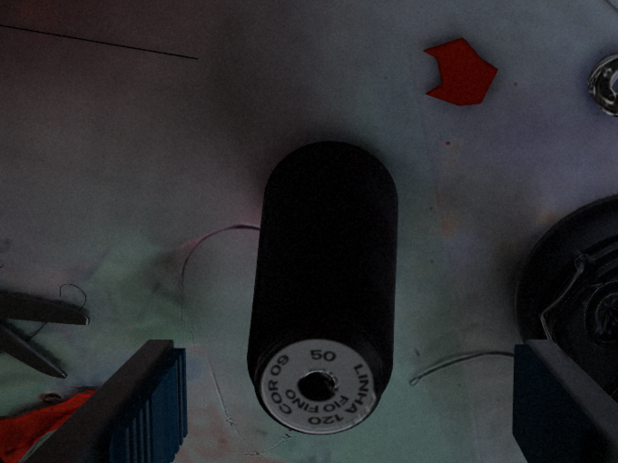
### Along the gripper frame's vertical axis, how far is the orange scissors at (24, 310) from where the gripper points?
In the end effector's frame, the vertical correction needed to align with the orange scissors at (24, 310) is 1.7 centimeters down.

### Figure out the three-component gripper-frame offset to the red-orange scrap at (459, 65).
The fingertips need to go 3.9 centimeters right, 8.1 centimeters up and 9.9 centimeters forward.

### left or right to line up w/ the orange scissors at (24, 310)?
left

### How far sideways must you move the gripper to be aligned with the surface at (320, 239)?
Best guess: 0.8 centimeters left.

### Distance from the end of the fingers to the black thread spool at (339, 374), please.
1.1 centimeters in a straight line.

